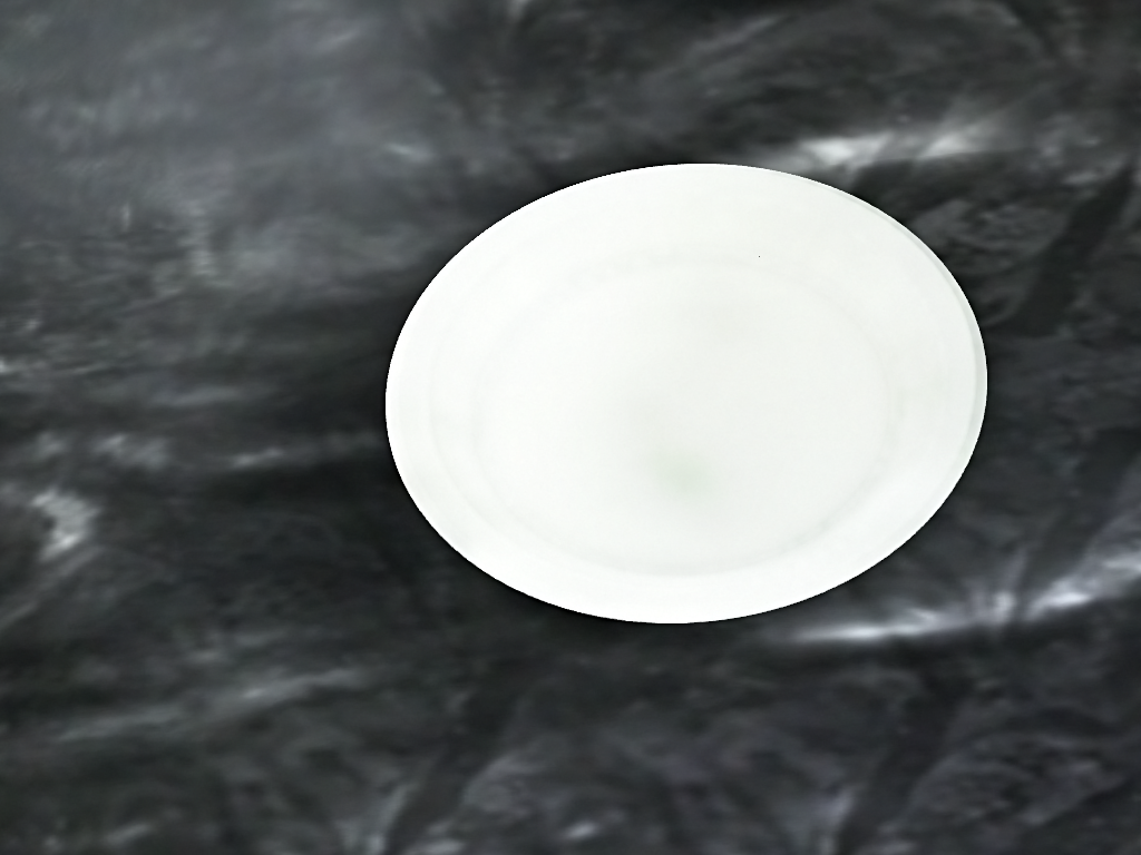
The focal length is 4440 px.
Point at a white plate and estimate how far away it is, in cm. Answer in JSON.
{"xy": [659, 411], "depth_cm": 171.1}
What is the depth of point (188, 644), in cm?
165.9
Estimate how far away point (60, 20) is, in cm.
188.0
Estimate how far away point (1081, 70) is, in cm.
181.2
